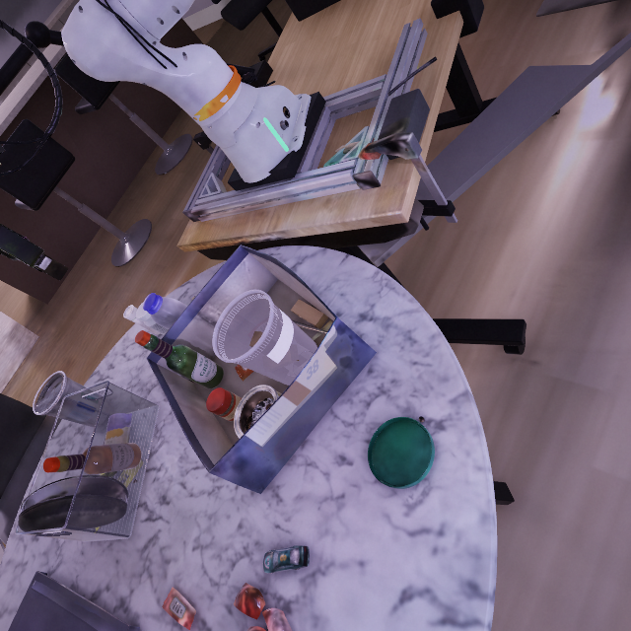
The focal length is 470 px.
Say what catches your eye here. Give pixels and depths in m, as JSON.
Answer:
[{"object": "clear organizer", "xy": [115, 439], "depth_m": 0.843}, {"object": "clear cup", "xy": [235, 340], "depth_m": 0.740}, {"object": "wooden block", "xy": [315, 315], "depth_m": 0.804}, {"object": "green lid", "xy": [404, 459], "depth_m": 0.603}]

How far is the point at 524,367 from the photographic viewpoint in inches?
52.72

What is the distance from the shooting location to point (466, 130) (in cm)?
104.7

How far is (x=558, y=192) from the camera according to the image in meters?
1.551

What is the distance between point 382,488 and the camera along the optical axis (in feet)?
1.990

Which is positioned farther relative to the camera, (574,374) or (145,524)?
(574,374)

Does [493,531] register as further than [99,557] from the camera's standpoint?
No

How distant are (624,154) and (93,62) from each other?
59.71 inches

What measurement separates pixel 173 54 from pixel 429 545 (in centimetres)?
82.6

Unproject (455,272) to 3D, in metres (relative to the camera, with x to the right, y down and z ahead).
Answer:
(0.484, -0.148, 1.629)

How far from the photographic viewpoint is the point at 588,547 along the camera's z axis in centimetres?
106.2

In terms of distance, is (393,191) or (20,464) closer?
(393,191)

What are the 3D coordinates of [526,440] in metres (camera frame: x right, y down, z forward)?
(0.556, 0.328, 1.242)

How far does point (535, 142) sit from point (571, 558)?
1353 mm

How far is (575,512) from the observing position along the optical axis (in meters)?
1.108

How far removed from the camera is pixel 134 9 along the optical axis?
0.698 meters

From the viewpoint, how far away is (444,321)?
142.7cm

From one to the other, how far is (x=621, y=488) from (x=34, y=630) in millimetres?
1221
